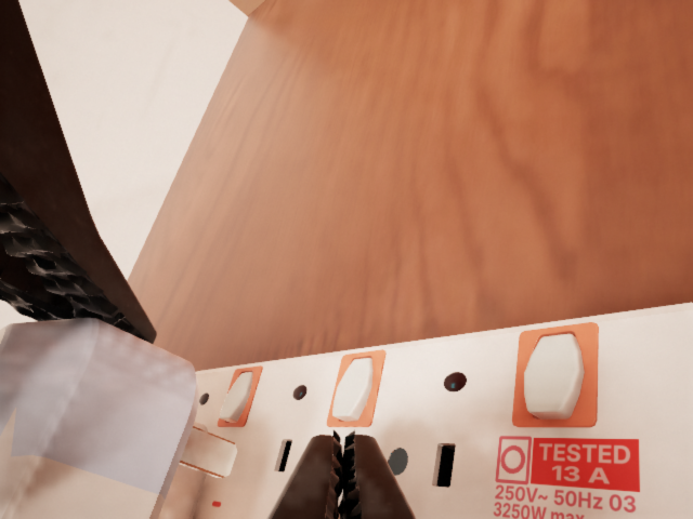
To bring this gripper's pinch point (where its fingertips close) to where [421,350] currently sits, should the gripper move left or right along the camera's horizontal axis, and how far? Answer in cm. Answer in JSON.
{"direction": "right", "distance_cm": 1.9}

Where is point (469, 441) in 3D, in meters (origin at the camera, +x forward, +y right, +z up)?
(0.115, 0.025, -0.037)

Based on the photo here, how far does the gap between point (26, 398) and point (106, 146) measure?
39.3cm

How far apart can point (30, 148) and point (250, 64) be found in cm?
42.5

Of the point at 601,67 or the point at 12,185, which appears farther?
the point at 601,67

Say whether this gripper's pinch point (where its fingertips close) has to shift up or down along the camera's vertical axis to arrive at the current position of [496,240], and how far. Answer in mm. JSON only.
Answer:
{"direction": "up", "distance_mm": 41}

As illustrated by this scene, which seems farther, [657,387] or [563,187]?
[563,187]

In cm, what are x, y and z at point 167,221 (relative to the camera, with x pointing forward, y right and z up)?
(42.8, -13.4, 2.9)

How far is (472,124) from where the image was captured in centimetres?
21.0

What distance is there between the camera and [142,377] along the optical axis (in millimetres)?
95

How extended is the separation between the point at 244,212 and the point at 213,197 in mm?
60

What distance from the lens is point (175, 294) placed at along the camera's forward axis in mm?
342

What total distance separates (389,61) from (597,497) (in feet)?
0.79

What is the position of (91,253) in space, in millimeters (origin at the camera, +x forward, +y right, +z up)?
(91, -41, 1)

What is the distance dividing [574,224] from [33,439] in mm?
134

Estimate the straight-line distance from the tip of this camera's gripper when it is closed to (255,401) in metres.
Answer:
0.09

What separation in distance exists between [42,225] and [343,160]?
0.20m

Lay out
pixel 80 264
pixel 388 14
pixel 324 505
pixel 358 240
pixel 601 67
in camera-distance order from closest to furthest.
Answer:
pixel 324 505 < pixel 80 264 < pixel 601 67 < pixel 358 240 < pixel 388 14

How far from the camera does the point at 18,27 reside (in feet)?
0.23

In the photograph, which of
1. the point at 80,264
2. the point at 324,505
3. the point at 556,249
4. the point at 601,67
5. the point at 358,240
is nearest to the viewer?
the point at 324,505

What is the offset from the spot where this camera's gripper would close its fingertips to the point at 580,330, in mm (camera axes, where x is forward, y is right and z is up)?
(11, 45, 22)

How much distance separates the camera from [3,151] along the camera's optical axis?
70 mm

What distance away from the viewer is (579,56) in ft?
0.61

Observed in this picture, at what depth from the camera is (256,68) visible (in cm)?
45.4

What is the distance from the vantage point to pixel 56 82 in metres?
0.42

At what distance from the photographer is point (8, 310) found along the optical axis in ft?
1.22
